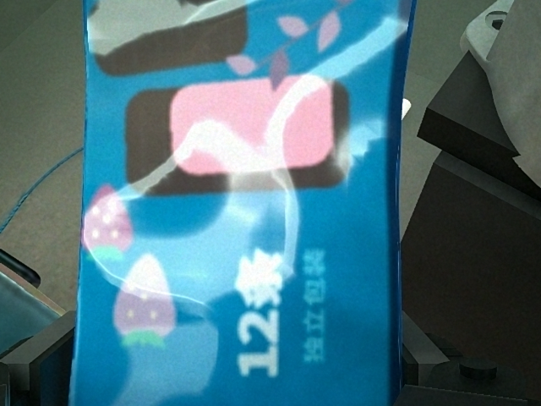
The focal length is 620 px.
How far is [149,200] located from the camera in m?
0.099

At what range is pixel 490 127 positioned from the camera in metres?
0.303

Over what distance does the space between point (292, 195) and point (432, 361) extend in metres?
0.032

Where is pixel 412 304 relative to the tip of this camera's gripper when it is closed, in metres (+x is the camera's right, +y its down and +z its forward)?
(0.112, 0.042, 0.333)

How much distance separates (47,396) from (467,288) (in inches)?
13.41

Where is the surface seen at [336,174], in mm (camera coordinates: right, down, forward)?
(10, -4, 96)

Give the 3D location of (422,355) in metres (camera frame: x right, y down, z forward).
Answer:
(0.023, 0.023, 0.095)

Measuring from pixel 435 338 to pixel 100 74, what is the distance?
78mm

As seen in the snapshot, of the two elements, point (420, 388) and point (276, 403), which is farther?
point (276, 403)

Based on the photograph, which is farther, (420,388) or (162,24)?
(162,24)

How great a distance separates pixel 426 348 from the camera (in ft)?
0.323

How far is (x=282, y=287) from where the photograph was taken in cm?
9.6

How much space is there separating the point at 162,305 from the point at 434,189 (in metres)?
0.265

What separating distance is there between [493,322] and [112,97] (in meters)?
0.364

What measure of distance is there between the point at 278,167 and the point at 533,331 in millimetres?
342

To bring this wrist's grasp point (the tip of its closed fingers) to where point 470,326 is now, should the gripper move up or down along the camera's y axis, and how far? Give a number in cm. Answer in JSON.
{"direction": "down", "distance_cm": 5.4}

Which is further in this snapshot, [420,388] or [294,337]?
[294,337]

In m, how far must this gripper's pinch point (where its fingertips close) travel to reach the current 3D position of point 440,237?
0.268

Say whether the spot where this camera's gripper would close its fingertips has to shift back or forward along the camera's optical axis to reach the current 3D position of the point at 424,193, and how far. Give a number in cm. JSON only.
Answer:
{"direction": "forward", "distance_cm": 22.1}

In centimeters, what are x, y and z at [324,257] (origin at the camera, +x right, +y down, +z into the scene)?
(0.8, 0.8, 9.6)

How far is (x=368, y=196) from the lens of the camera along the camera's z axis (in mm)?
96

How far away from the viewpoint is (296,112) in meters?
0.097

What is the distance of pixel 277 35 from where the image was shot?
10.0cm

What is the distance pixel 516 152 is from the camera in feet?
0.970

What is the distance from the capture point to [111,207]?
0.099 meters
